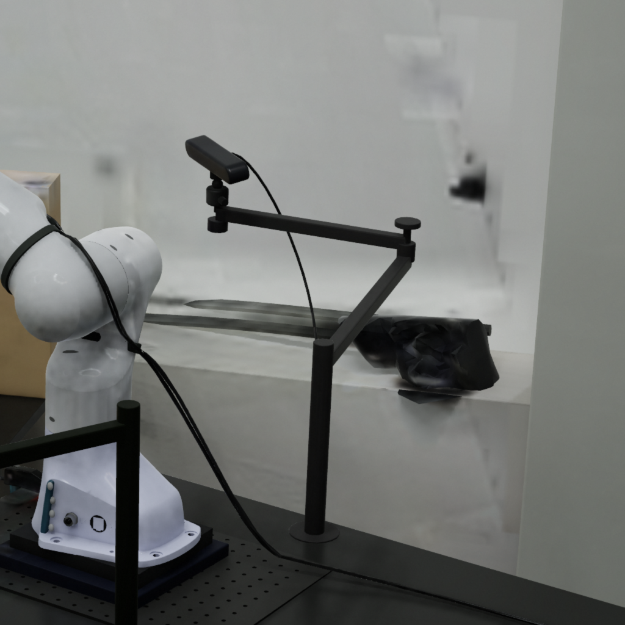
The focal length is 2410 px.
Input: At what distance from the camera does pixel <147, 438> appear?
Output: 4.44m
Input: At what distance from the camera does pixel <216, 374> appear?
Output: 4.36m
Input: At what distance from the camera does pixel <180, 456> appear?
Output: 4.44m
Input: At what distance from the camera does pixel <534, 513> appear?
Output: 4.20m
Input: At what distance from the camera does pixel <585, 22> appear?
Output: 3.90m
